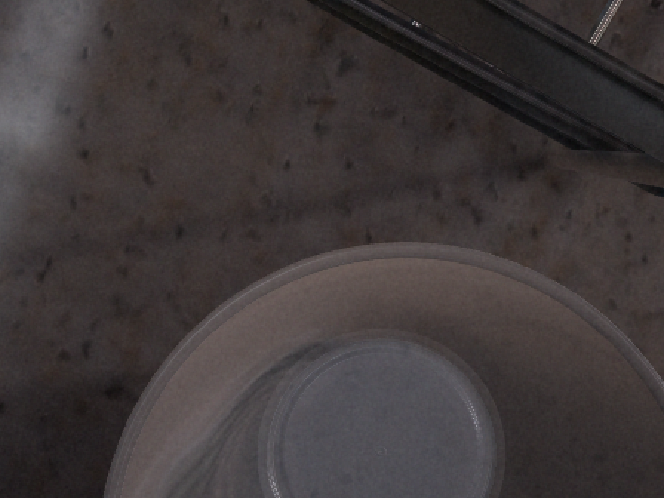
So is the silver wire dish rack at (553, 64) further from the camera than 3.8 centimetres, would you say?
Yep.
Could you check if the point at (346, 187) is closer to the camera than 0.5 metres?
Yep.
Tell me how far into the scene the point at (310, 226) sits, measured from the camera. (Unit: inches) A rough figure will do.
8 inches.
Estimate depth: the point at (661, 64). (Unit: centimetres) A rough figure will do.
20 centimetres.
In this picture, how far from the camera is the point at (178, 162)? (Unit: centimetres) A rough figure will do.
20 centimetres.
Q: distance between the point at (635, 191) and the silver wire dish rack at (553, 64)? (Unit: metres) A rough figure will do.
0.12 metres.
